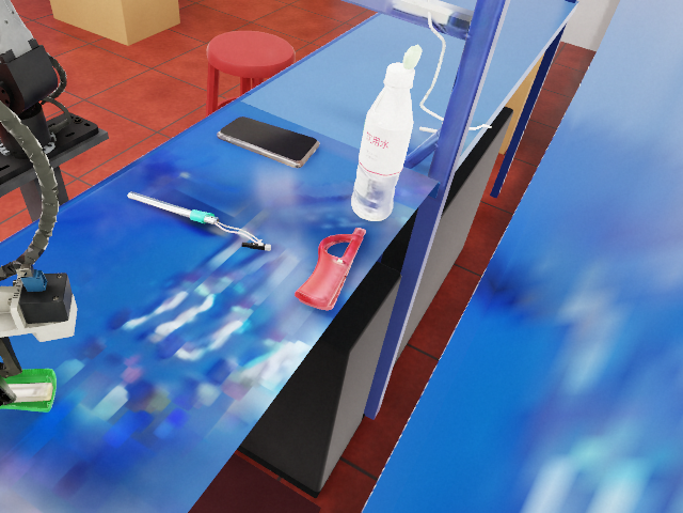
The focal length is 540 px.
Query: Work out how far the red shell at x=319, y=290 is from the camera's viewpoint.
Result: 24.7 in.
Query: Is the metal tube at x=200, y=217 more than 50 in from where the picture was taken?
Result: No.
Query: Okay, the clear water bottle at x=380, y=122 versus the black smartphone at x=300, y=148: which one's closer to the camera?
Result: The clear water bottle.
